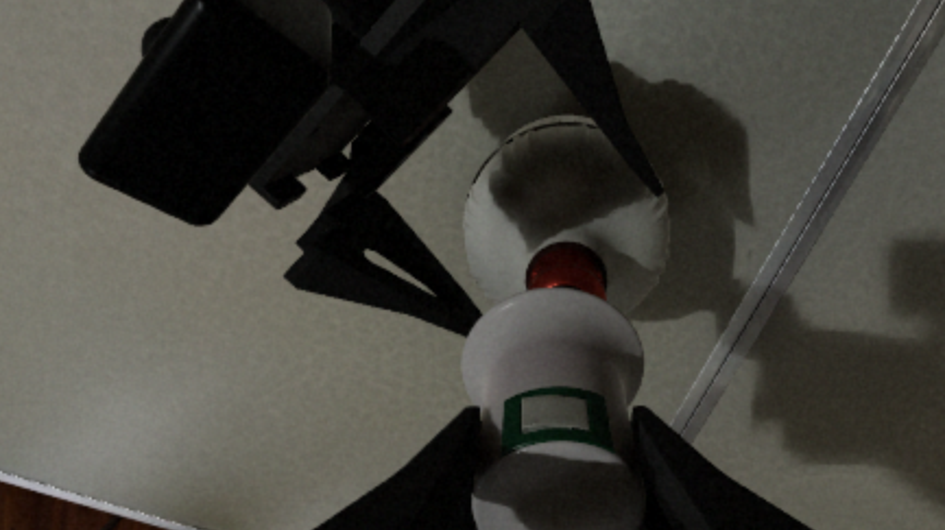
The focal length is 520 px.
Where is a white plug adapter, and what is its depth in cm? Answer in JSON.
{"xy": [527, 395], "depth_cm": 10.1}
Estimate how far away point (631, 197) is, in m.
0.210
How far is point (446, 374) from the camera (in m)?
0.373
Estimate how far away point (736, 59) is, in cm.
28.8
